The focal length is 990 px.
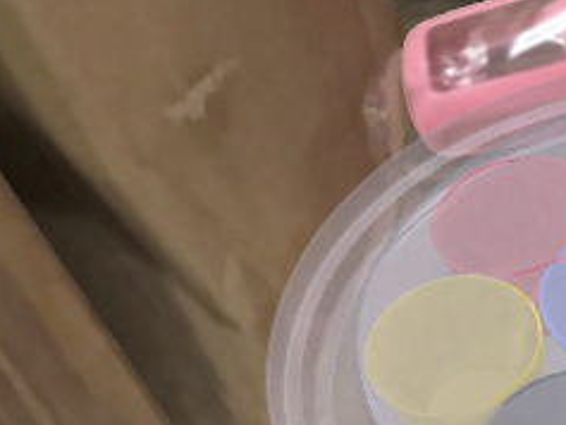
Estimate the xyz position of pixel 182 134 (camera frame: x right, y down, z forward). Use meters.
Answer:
(-0.041, -0.032, 0.403)

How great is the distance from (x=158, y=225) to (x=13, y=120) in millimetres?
84

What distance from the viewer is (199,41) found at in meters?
0.417

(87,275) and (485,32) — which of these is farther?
(485,32)

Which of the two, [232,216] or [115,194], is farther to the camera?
[232,216]

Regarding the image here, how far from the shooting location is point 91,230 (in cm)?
35.5

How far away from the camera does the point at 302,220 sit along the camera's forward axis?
489mm

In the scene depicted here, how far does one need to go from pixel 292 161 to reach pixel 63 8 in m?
0.170

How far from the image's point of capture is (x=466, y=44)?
517mm

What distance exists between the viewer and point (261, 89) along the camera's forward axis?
0.461m

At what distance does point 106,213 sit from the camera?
357mm

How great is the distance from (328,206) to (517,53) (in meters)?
0.116

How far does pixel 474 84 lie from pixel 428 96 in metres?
0.023

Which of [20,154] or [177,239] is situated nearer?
[20,154]

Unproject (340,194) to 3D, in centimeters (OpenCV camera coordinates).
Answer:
(2.9, -0.9, 52.8)

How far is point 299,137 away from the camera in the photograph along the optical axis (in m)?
0.492

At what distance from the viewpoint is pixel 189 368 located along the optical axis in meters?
0.408

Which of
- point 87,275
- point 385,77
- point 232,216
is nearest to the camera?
point 87,275

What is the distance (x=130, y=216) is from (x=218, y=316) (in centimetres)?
7.2

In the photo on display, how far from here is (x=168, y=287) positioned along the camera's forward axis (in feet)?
1.273

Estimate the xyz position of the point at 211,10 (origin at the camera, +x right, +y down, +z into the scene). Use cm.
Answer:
(-3.1, -8.6, 42.7)

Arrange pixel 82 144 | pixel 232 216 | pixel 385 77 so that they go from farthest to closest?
1. pixel 385 77
2. pixel 232 216
3. pixel 82 144
